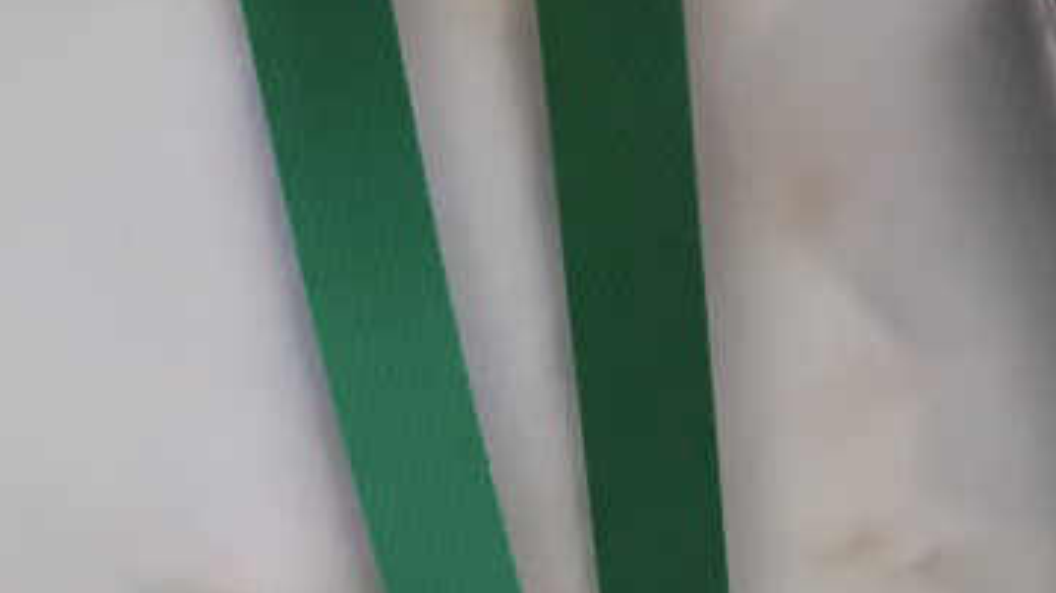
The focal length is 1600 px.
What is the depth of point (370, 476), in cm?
18.5
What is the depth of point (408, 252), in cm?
17.7
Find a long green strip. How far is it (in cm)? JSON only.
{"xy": [612, 33], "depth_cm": 16.5}
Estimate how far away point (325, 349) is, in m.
0.181
